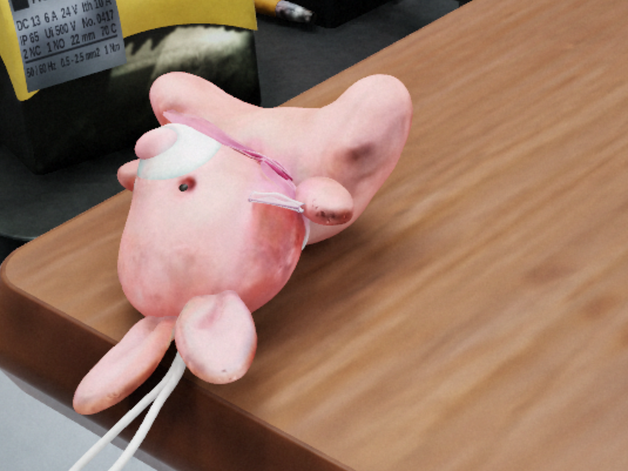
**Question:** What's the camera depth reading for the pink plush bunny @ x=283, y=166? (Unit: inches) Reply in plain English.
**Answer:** Seen from the camera, the pink plush bunny @ x=283, y=166 lies at a depth of 14.1 inches.

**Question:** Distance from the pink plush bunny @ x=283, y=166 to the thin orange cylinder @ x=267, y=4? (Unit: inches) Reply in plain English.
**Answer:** Between the thin orange cylinder @ x=267, y=4 and the pink plush bunny @ x=283, y=166, the distance is 9.0 inches.

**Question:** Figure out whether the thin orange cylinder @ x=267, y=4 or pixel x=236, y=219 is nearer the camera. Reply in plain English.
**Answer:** Of the thin orange cylinder @ x=267, y=4 and pixel x=236, y=219, the one nearer the lens is pixel x=236, y=219.

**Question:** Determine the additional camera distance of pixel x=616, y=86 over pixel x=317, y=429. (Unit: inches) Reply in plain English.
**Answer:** Measured from the camera, pixel x=616, y=86 sits behind pixel x=317, y=429 by 4.2 inches.

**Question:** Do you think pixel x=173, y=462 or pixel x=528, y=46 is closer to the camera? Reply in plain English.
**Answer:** For pixel x=173, y=462 versus pixel x=528, y=46, closer to the camera is pixel x=173, y=462.

